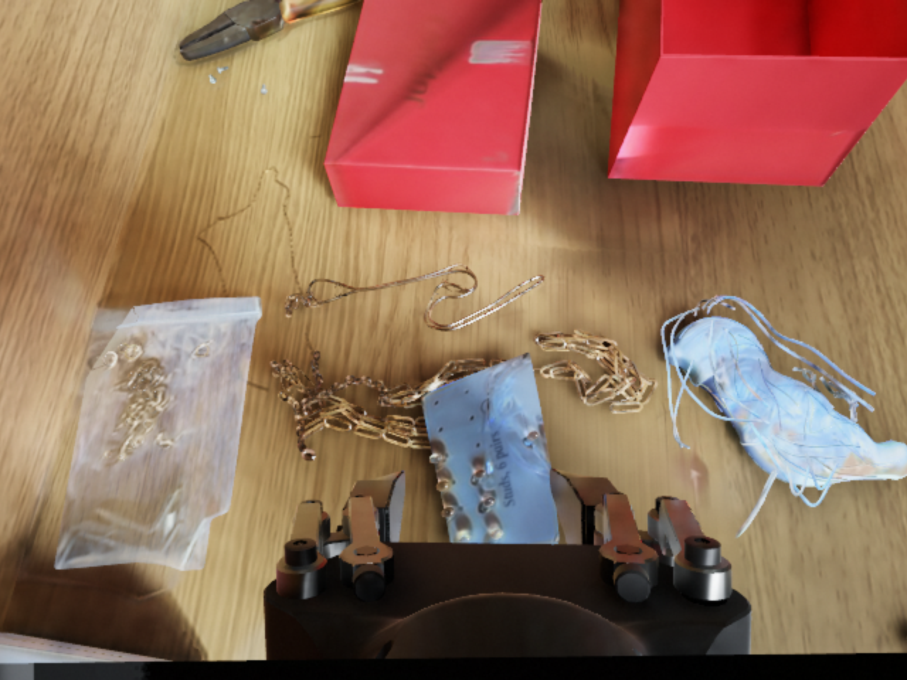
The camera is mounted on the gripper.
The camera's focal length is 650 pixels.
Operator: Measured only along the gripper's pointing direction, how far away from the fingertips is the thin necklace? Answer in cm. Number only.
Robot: 8.5
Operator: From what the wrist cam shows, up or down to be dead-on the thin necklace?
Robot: up
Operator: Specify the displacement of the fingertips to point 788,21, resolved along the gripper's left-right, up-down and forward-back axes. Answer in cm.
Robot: 16.6 to the right; 21.0 up; 13.4 forward
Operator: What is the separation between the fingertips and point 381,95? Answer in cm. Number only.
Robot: 19.7
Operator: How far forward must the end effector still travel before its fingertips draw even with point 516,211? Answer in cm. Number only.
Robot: 9.4
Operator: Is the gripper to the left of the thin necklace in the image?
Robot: no
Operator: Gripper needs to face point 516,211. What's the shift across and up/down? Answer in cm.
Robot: 2.2 to the right; 10.8 up
